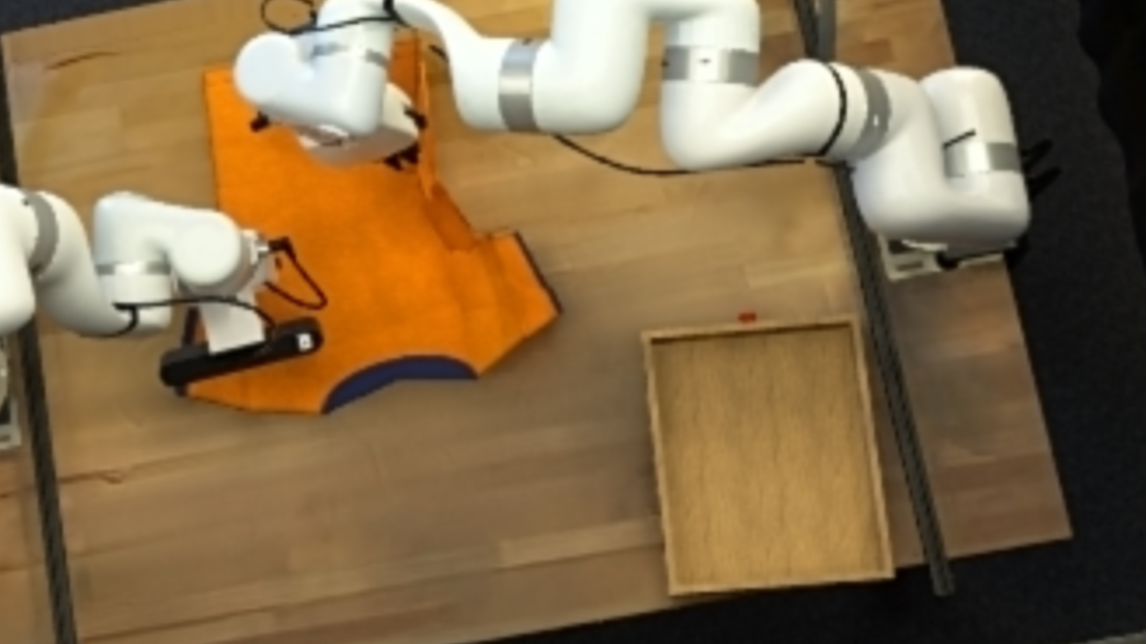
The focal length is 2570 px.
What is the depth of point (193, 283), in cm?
252.9
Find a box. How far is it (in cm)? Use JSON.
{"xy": [775, 492], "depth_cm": 271.5}
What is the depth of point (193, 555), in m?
2.766
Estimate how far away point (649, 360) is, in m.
2.736
